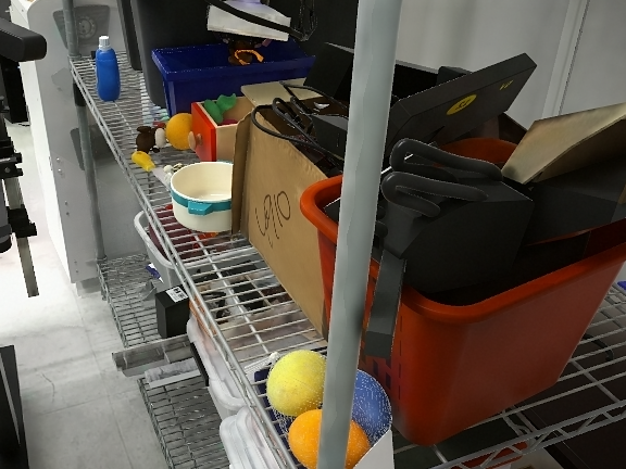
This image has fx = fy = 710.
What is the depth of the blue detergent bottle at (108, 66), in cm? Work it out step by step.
Real span ≈ 10.3 cm
Opposite edges: (108, 49), (108, 100)
Span in the image = 100 - 49 = 51 px
Distance = focal length * real span / span in the image = 710 * 10.3 / 51 = 143.4 cm
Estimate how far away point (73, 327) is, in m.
2.001
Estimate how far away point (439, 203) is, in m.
0.576
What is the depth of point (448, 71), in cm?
93.2
